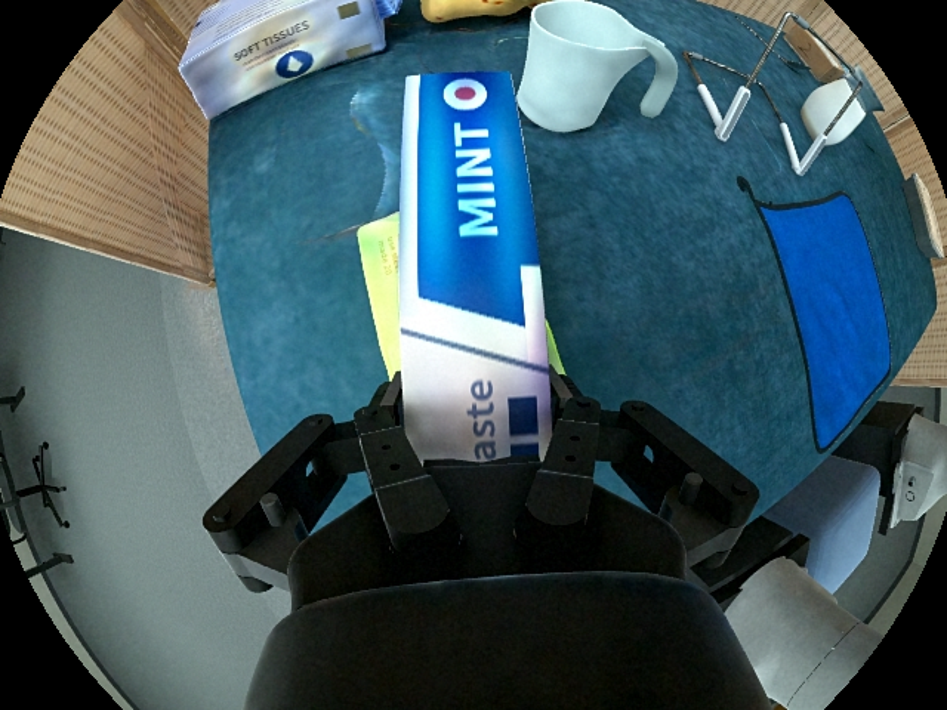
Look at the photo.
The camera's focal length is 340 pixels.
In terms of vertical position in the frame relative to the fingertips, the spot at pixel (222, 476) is further down.
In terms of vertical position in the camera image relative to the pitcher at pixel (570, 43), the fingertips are further down.
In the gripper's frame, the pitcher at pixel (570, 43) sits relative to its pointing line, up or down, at 202 mm up.
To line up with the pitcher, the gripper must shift right.
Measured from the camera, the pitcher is 147 mm away.
